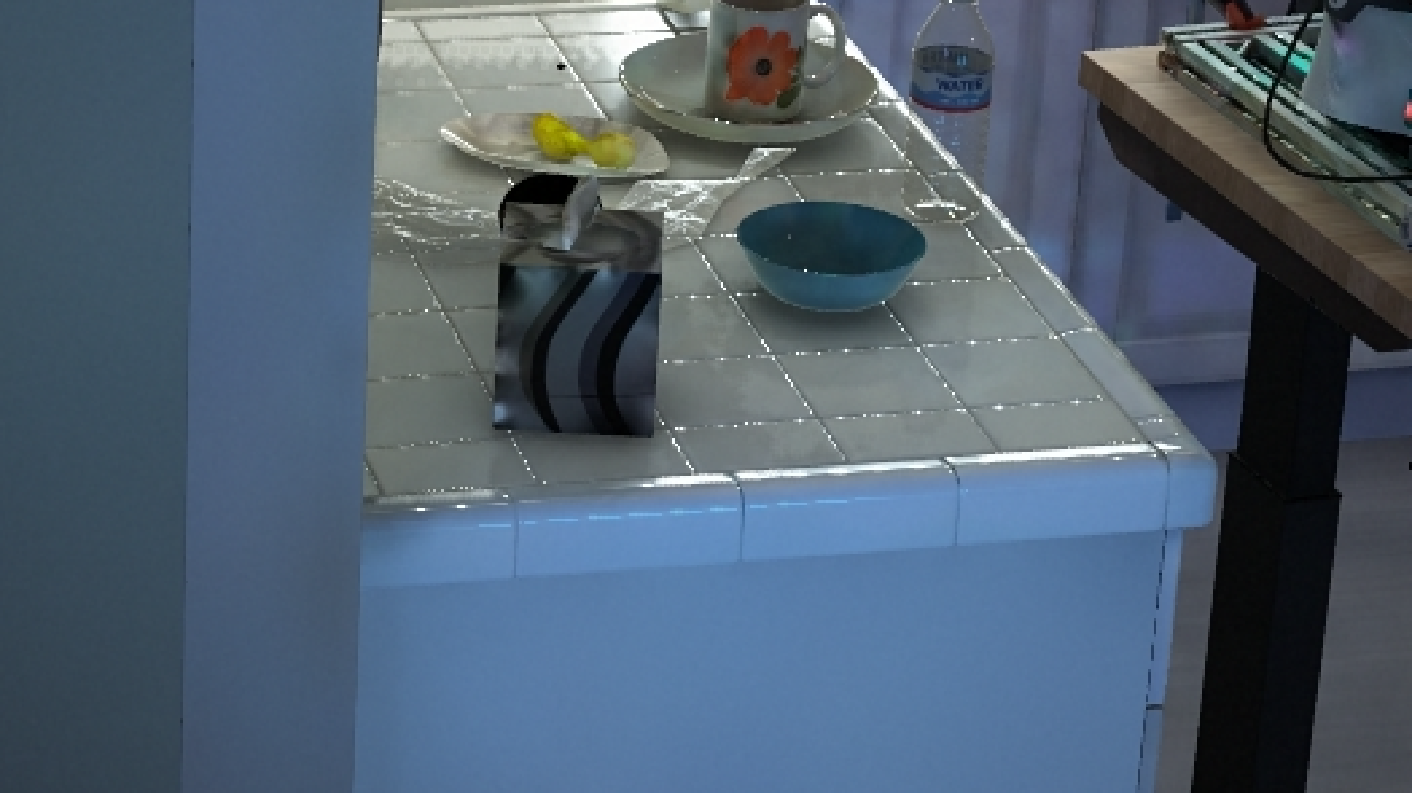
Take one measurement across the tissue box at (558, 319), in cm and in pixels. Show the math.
Physical size ≈ 11.3 cm
Edge pixels: (497, 316), (658, 324)
Size in pixels = sqrt((658 - 497)^2 + (324 - 316)^2) = 161 px
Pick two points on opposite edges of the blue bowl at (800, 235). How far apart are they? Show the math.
Physical size ≈ 14.0 cm
Edge pixels: (744, 256), (921, 256)
Size in pixels = 921 - 744 = 177 px
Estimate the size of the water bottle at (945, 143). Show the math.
Physical size ≈ 17.8 cm
Edge pixels: (939, 222), (957, 3)
Size in pixels = sqrt((957 - 939)^2 + (222 - 3)^2) = 220 px
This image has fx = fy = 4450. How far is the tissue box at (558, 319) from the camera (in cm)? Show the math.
Depth = focal length * physical size / size in pixels = 4450 * 11.3 / 161 = 312.3 cm
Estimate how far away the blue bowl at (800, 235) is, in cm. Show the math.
Depth = focal length * physical size / size in pixels = 4450 * 14.0 / 177 = 352.0 cm
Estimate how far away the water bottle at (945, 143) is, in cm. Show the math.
Depth = focal length * physical size / size in pixels = 4450 * 17.8 / 220 = 360.0 cm
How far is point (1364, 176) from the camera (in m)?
3.712
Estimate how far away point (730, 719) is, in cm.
314.2
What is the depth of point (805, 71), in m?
3.793
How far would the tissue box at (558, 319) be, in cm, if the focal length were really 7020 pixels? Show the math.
Depth = focal length * physical size / size in pixels = 7020 * 11.3 / 161 = 492.7 cm
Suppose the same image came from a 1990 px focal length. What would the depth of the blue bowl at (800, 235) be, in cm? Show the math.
Depth = focal length * physical size / size in pixels = 1990 * 14.0 / 177 = 157.4 cm
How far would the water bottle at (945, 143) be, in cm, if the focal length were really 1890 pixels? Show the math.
Depth = focal length * physical size / size in pixels = 1890 * 17.8 / 220 = 152.9 cm
